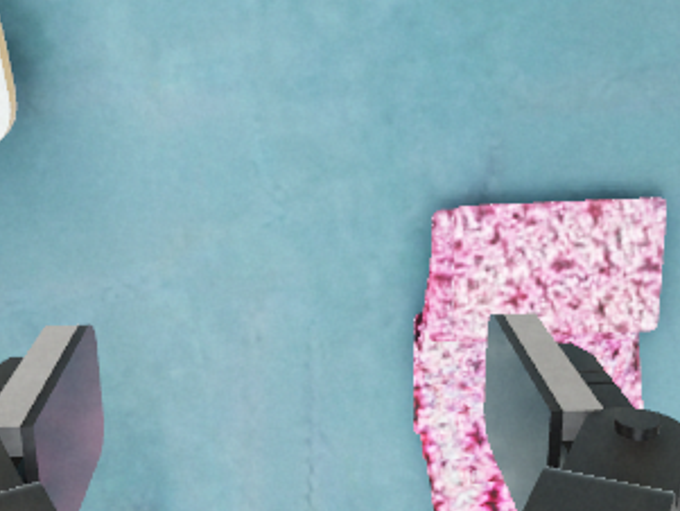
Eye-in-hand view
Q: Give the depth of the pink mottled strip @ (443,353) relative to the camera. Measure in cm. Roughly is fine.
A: 42 cm.
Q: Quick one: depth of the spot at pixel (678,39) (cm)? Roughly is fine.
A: 39 cm.
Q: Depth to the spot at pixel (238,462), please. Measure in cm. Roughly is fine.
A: 44 cm.
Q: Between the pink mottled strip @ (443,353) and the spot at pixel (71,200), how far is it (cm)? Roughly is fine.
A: 17 cm.
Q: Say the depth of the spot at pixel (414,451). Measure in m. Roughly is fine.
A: 0.44 m.
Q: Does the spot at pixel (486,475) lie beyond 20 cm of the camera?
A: Yes.
